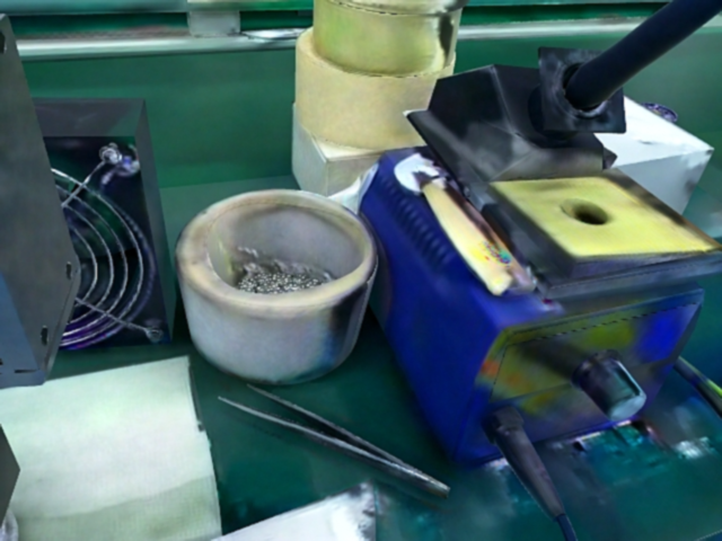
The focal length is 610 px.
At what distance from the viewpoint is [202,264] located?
1.003 feet

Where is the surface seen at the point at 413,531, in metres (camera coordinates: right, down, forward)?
(0.023, 0.113, 0.264)

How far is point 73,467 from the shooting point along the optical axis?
27.4 centimetres

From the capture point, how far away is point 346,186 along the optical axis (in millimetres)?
396

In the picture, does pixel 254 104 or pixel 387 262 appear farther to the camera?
pixel 254 104

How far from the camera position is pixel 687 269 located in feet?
0.822

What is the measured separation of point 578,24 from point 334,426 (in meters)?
0.752

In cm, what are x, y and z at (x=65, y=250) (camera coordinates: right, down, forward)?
(-8.7, -0.6, 17.9)

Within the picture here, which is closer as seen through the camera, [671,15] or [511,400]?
[671,15]

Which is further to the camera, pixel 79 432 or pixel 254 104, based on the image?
pixel 254 104

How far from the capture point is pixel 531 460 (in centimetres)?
25.3

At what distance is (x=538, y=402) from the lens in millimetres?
280

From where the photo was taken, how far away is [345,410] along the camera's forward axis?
310 mm

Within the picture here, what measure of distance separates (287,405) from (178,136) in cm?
30.3

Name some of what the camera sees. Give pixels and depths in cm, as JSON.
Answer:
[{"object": "black soldering iron stand", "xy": [535, 117], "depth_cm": 29.3}, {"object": "beige cup", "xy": [273, 335], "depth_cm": 29.5}, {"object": "steel tweezers", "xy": [350, 442], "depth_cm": 29.2}, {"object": "dark soldering iron", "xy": [644, 40], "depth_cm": 22.2}, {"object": "yellow sponge", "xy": [564, 231], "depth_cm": 24.8}]

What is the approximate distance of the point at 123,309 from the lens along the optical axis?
31.5 cm

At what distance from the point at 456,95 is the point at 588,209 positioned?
0.323 ft

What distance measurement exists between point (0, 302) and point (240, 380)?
18.7 centimetres
